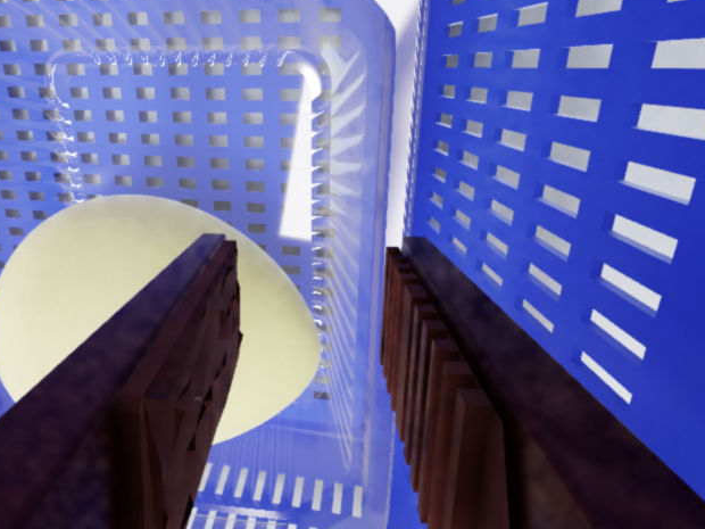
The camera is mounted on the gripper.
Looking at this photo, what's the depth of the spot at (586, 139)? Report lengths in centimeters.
7.0

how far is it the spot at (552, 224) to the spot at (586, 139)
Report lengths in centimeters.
1.5

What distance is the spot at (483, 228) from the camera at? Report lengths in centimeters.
10.3

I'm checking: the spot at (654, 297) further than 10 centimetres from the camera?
Yes.

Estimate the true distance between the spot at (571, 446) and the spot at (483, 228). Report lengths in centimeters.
7.5

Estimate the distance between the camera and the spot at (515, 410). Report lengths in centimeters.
3.5

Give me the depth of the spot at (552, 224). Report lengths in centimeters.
7.9

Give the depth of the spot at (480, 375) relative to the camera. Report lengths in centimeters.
4.2

